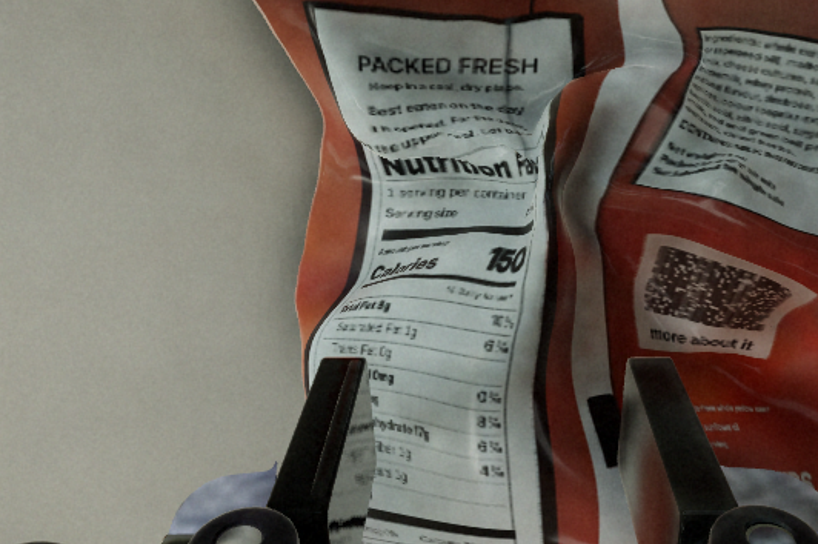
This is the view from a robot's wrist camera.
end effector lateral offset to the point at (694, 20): right 33 millimeters
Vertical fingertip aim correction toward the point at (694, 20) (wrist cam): up
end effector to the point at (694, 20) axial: 35 millimeters
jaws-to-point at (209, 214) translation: left 60 millimeters, up 15 millimeters and forward 48 millimeters
